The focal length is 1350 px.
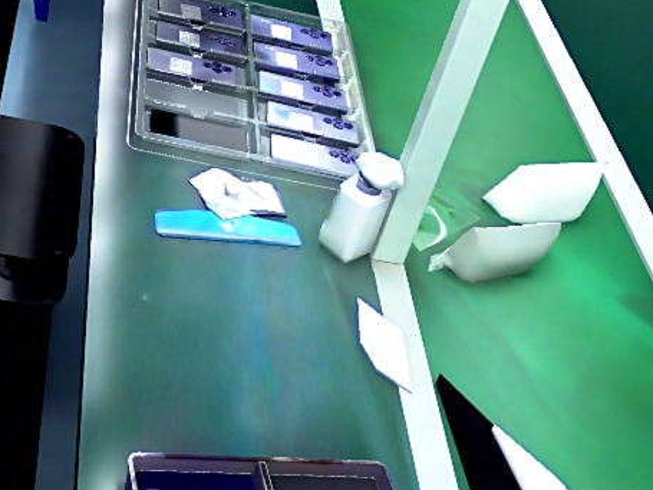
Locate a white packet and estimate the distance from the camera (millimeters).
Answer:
[485, 249], 2080 millimeters

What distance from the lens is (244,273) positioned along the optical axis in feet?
6.393

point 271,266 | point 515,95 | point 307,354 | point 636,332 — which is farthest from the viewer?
point 515,95

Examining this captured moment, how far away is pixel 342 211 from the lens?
201.1cm

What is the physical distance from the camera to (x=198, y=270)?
1.921m

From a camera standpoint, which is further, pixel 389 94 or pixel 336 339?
pixel 389 94

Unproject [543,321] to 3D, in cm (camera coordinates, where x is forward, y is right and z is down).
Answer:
(209.5, 33.2, 11.6)

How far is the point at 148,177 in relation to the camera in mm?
2074

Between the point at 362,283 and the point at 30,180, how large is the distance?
883 millimetres

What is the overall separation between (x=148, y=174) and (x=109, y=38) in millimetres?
425

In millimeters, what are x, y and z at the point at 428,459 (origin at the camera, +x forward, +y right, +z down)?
(1747, 130, 274)

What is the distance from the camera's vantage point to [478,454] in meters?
1.766

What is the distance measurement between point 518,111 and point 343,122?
0.453 metres

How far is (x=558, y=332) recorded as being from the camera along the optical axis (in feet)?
6.833

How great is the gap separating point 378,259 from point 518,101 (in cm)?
75.9

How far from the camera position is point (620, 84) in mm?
2883

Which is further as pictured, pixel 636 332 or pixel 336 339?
pixel 636 332

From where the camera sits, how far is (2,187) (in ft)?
8.395

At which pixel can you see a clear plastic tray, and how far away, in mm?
[207,95], 2327 mm
